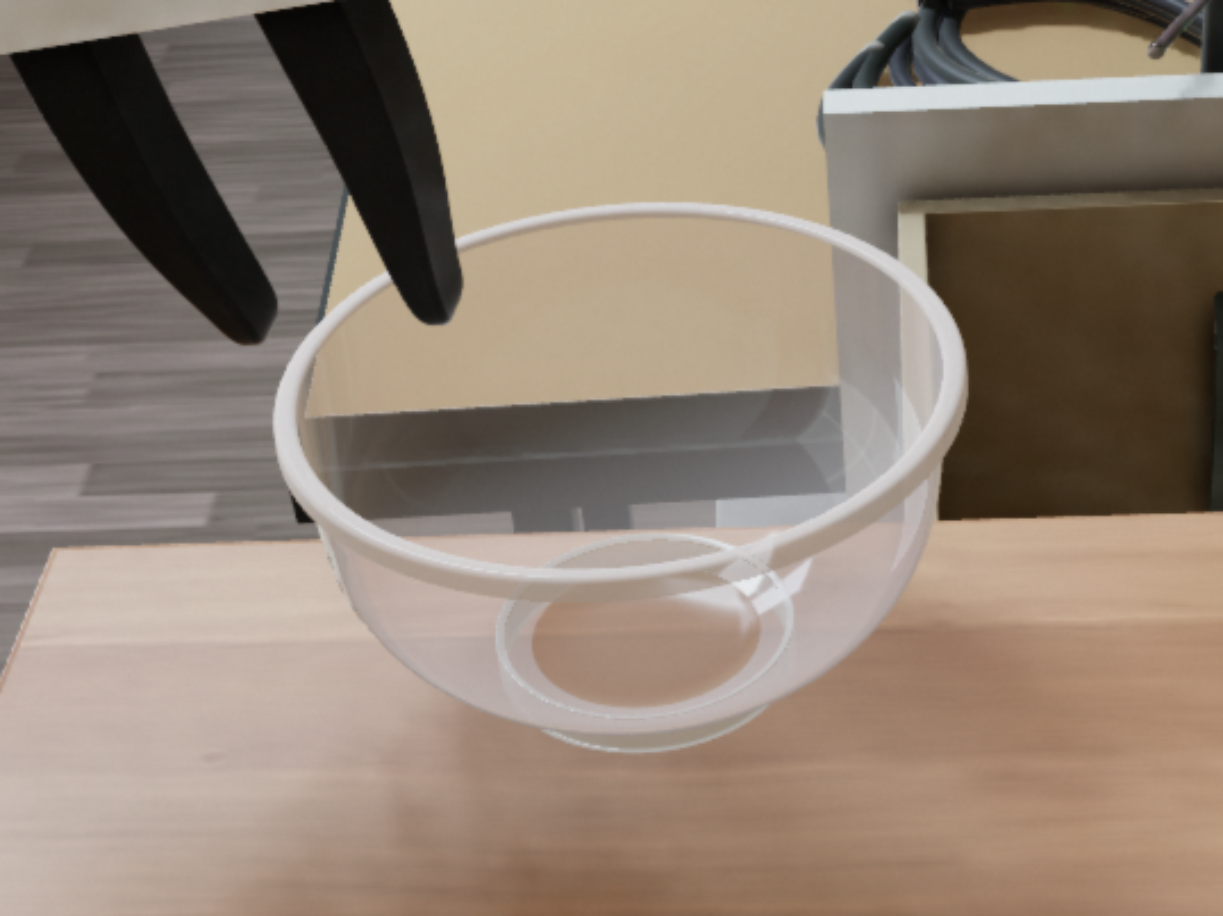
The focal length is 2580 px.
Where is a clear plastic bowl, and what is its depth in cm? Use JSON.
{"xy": [667, 367], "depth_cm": 67.6}
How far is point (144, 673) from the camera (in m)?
0.658
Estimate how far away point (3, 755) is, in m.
0.637
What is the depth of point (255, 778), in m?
0.623
